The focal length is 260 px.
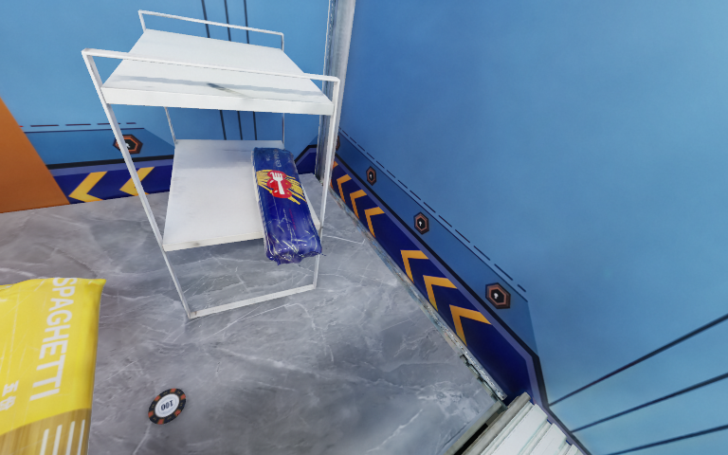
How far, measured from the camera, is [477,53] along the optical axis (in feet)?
1.22

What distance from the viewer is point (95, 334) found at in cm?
24.3

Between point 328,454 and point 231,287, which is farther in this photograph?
point 231,287

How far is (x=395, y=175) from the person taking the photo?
1.908 feet

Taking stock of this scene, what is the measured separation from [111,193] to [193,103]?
552 millimetres

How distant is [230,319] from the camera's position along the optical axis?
425 millimetres

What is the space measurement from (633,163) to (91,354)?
0.54 meters

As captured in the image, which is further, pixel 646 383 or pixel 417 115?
pixel 417 115

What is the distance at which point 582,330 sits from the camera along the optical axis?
1.113 feet

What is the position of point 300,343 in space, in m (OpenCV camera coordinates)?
(-0.101, 0.186, 0.419)

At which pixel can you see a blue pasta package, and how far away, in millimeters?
(291, 204), 354 millimeters

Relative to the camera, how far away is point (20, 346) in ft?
0.70

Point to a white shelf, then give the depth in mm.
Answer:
[209,209], 375 mm

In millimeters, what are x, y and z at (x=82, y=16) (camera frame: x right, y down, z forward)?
(-452, -339, 420)

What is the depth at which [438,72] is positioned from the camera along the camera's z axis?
430 mm

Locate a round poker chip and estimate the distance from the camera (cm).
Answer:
(167, 406), 32.7 cm

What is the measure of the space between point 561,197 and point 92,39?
0.77m

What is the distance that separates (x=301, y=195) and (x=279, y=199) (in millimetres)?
38

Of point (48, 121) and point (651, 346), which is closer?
point (651, 346)

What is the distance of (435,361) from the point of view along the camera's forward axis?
440 mm
